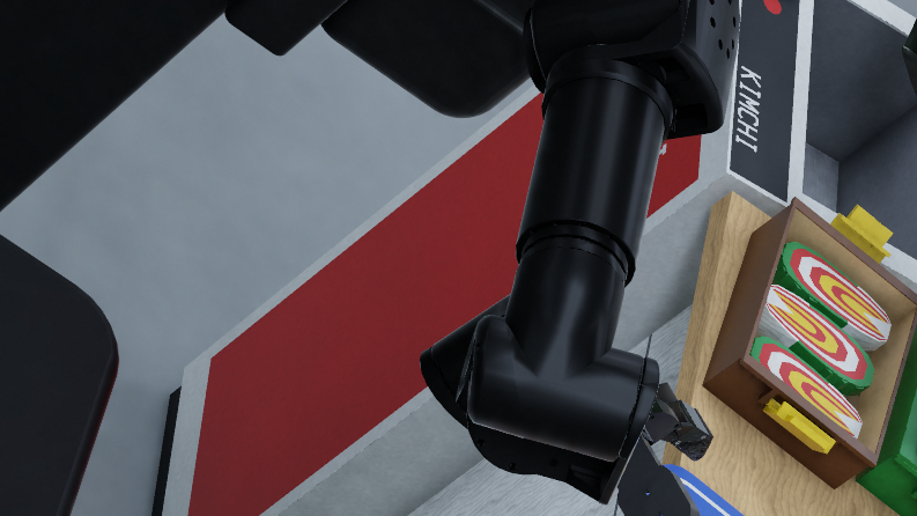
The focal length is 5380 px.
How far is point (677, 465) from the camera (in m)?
4.374
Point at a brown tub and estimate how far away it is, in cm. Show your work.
Location: (821, 452)
Endpoints: (727, 308), (904, 365)
Size in the image = sqrt((904 - 727)^2 + (365 - 308)^2) = 186 px
Physical size: about 16.2 cm
Depth = focal length * physical size / size in the image = 5380 * 16.2 / 186 = 468.6 cm
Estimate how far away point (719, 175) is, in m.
4.597
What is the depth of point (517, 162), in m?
4.933
